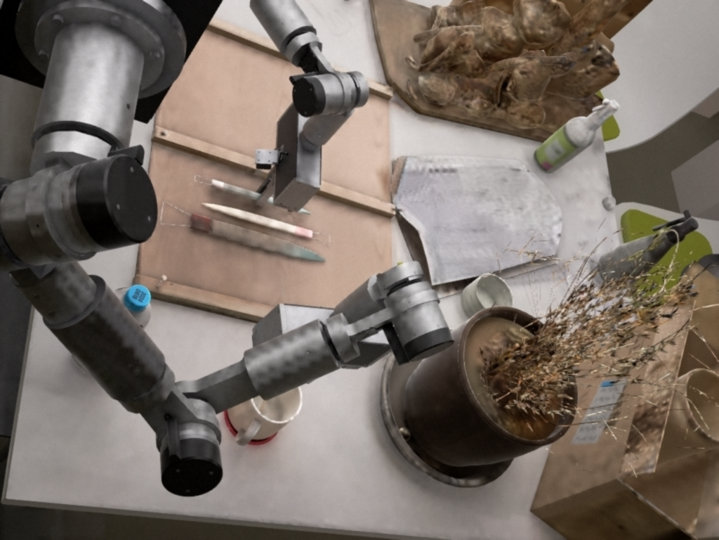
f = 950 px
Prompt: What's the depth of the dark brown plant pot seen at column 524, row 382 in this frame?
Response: 1.40 m

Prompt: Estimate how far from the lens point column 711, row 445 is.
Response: 1.49 m

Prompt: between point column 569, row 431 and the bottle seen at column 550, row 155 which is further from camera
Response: the bottle seen at column 550, row 155

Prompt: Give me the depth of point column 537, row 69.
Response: 1.87 m

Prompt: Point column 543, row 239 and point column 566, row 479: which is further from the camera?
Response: point column 543, row 239

